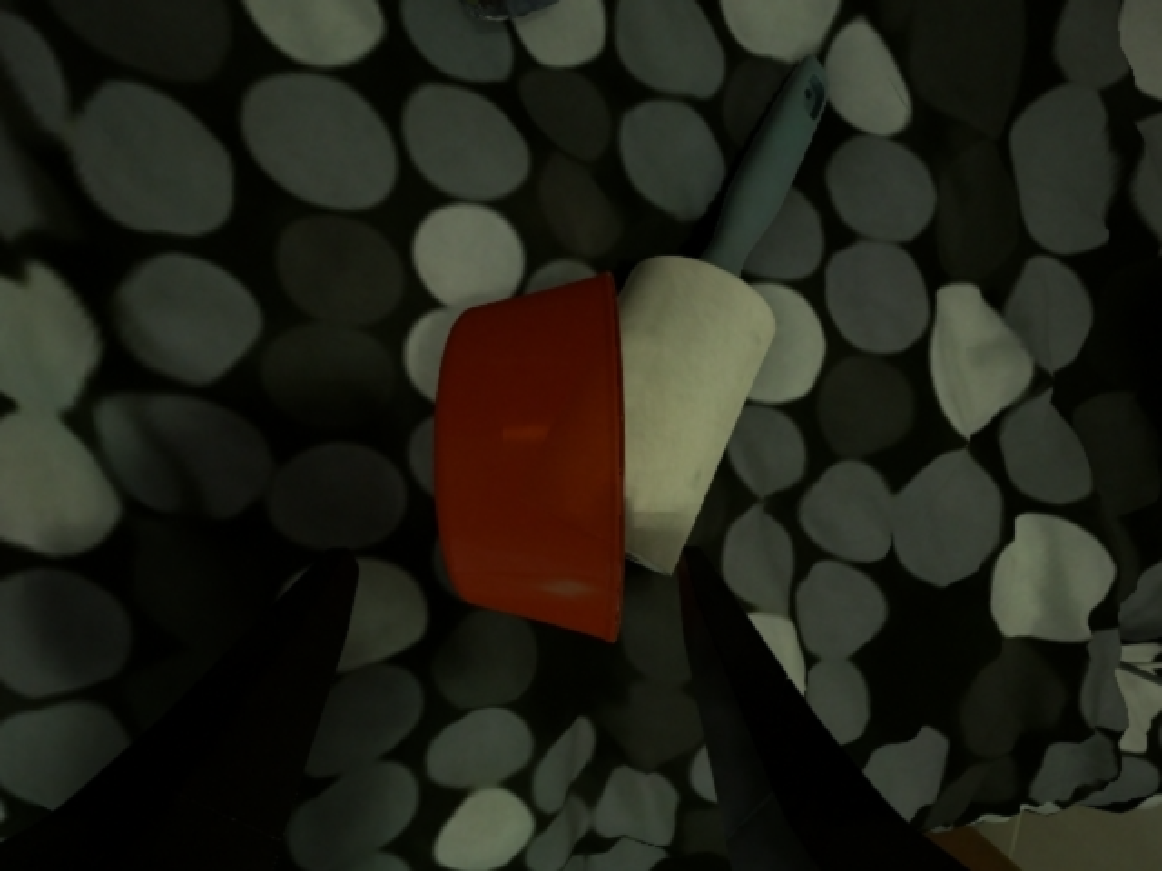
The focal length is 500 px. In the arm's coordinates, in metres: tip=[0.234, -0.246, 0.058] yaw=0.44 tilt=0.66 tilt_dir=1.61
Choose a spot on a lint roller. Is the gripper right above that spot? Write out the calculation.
Lint roller: at (719, 343)
Going straight down, the gripper lands at: (515, 552)
Gap right in the image: about 0.076 m
Gap up in the image: about 0.053 m
Image right, in the arm's axes = (cos(yaw), sin(yaw)) = (cos(0.44), sin(0.44)) = (0.905, 0.426)
Image up, in the arm's axes = (-sin(yaw), cos(yaw)) = (-0.426, 0.905)
Move = gap right * image right + gap up * image up = 0.076 * (0.905, 0.426) + 0.053 * (-0.426, 0.905) = (0.046, 0.080) m
Target = tip + move = (0.234, -0.246) + (0.046, 0.080) = (0.280, -0.166) m
Length of the move = sqrt(0.046^2 + 0.080^2) = 0.092 m
Lined up (within 0.02 m)? 0.092 >= 0.02, so no
